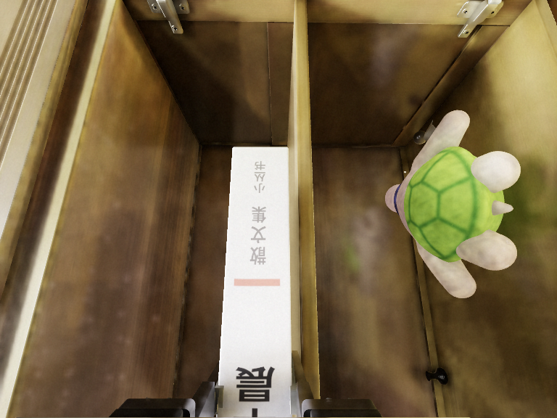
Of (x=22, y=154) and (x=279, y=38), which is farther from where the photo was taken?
(x=279, y=38)

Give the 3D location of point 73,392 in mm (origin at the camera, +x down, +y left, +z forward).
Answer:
(164, 183, 244)

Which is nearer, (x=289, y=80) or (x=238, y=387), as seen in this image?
(x=238, y=387)

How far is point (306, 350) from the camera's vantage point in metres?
0.201

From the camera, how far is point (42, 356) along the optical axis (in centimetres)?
21.1

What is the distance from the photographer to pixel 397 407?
47.6 cm

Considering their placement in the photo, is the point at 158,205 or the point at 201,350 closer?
the point at 158,205

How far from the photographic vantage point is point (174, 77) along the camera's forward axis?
0.434 m

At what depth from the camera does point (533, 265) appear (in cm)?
30.8

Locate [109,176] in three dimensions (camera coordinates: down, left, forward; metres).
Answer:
(-0.035, 0.182, 0.292)

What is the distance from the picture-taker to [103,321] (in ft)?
0.935

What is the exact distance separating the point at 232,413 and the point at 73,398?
212 millimetres

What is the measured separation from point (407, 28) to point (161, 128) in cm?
37.0

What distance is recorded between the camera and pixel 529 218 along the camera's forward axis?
314mm

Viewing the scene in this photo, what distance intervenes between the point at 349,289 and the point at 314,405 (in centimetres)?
46.6

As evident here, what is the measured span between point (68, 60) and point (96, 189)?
12.6 centimetres

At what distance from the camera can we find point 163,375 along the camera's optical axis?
1.433 feet
